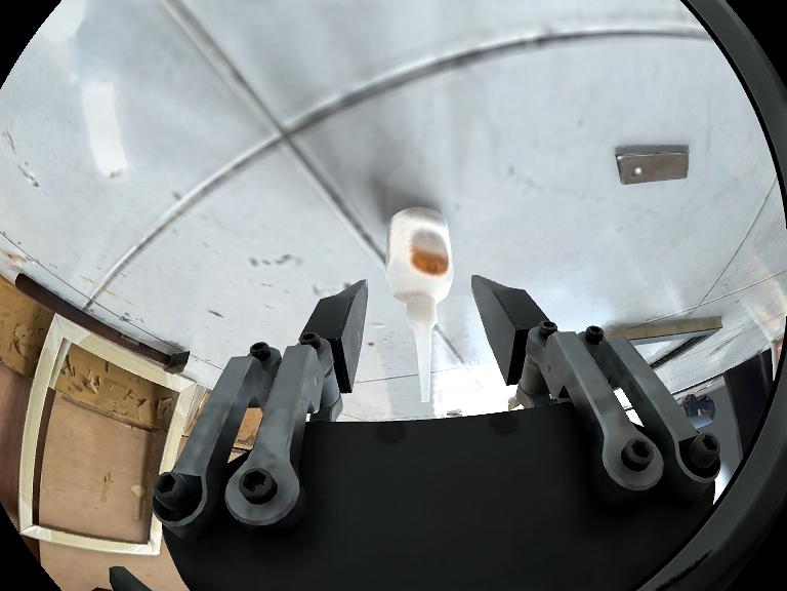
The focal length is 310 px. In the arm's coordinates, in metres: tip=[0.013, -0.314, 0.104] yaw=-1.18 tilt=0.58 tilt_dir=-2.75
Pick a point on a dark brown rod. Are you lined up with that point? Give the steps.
Dark brown rod: pixel (75, 314)
Spot straight below the gripper: (416, 234)
Error right in the picture ≈ -0.376 m
Error up in the picture ≈ -0.053 m
Picture right, in the arm's axes = (cos(yaw), sin(yaw)) = (cos(-1.18), sin(-1.18)) = (0.381, -0.925)
Picture up, in the arm's axes = (-sin(yaw), cos(yaw)) = (0.925, 0.381)
Move = error right · picture right + error up · picture up = -0.376 · (0.381, -0.925) + (-0.053) · (0.925, 0.381) = (-0.192, 0.328) m
Goal = tip + move = (0.013, -0.314) + (-0.192, 0.328) = (-0.179, 0.014) m
Length of the move = √((-0.192)² + 0.328²) = 0.380 m
Lined up (within 0.02 m)? 0.380 ≥ 0.02, so no
